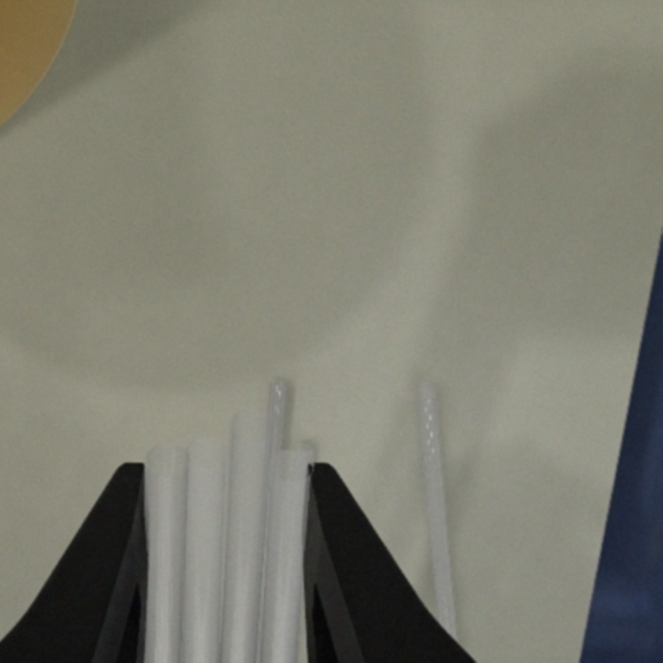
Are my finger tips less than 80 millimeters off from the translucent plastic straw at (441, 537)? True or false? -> false
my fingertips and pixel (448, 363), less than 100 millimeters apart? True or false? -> false
